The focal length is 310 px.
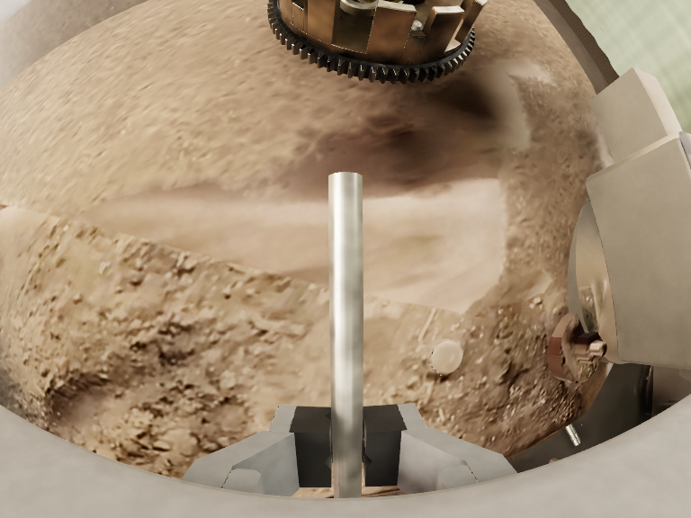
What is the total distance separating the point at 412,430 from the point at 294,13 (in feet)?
0.523

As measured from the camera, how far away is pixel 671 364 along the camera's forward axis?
4.37 inches

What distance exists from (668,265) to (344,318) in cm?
19.9

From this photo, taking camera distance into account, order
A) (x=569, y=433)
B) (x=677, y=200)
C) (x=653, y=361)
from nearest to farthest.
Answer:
(x=677, y=200)
(x=653, y=361)
(x=569, y=433)

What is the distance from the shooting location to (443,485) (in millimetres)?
41

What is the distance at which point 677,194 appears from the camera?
9.9 centimetres

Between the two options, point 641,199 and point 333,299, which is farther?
point 641,199

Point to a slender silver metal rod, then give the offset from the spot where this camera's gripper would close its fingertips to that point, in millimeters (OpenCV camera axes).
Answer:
(346, 251), offset (0, -50, -8)

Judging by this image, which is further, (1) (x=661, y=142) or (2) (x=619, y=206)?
(2) (x=619, y=206)

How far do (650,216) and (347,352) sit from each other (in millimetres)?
199

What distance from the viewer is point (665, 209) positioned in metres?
0.111

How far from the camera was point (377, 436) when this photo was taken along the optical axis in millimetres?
63

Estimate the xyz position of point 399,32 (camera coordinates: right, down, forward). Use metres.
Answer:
(0.022, -0.091, 0.101)

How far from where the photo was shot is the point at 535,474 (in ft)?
0.101

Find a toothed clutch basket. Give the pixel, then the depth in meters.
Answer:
(435,31), 0.100 meters

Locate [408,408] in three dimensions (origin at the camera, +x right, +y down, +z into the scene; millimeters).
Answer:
(17, 39, 74)

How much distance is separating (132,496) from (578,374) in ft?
0.777

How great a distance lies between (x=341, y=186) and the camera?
0.245 feet

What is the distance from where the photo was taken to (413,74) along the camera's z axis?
0.124 m
